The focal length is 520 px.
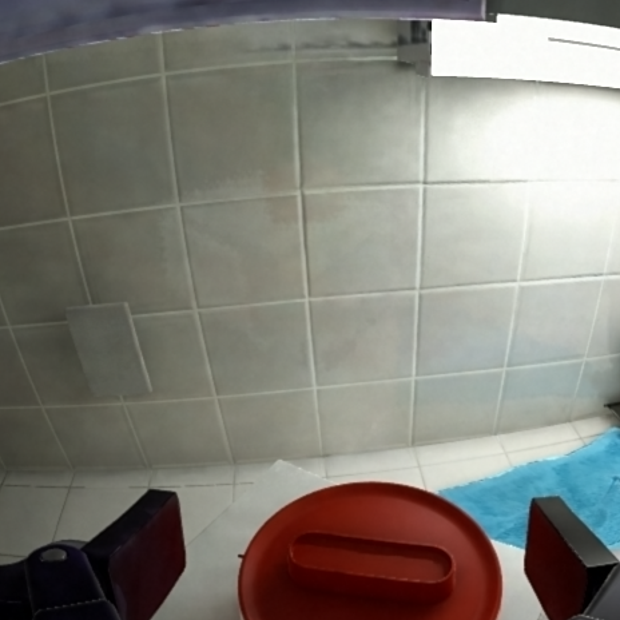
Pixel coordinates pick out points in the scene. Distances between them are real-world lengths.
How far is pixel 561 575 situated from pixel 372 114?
40.9 centimetres

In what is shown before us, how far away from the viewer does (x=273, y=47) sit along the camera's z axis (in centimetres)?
39.5

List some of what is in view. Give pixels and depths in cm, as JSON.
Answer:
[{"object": "round red container", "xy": [384, 581], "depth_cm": 19.8}]

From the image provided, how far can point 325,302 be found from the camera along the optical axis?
1.705 ft

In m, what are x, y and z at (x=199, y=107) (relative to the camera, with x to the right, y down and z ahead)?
(-0.098, -0.171, 0.418)

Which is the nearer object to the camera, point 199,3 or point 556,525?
point 556,525

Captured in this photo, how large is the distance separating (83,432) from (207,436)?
0.519 ft

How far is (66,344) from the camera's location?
528mm

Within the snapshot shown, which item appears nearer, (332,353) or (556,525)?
(556,525)

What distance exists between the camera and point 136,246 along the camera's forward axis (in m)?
0.478

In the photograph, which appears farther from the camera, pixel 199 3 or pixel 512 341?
pixel 512 341

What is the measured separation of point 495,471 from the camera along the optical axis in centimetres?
57.9

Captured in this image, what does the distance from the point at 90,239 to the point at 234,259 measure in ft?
0.472

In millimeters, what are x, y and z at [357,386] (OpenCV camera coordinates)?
(52, 86, 576)

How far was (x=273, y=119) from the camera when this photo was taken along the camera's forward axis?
1.400 feet

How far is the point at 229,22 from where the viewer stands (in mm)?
128

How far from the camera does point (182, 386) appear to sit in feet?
1.846

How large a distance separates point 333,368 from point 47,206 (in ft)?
1.111
